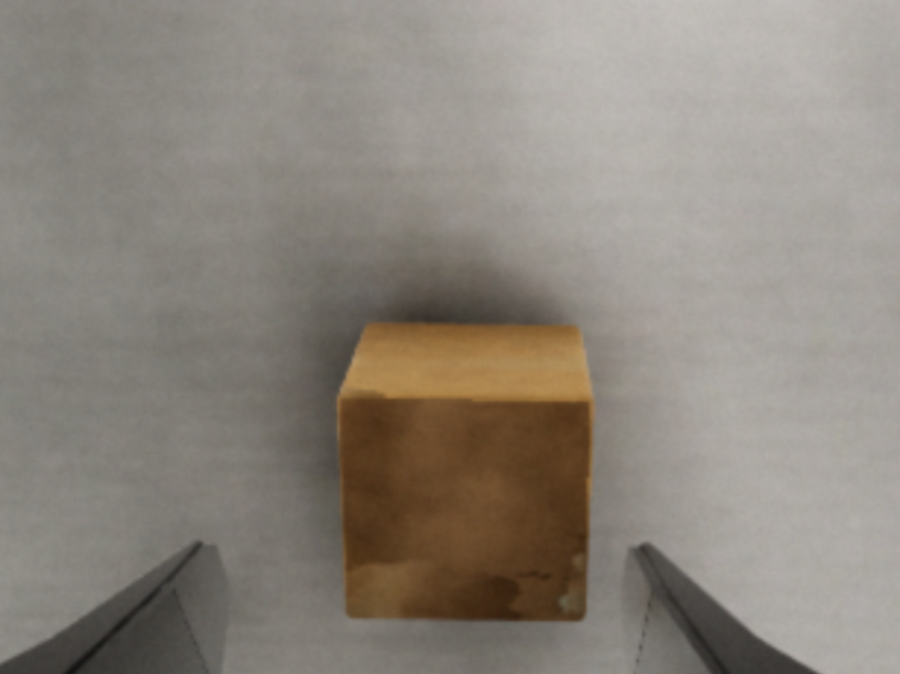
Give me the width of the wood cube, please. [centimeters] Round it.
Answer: Roughly 3 centimetres.
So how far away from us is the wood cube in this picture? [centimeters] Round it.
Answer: Roughly 14 centimetres.
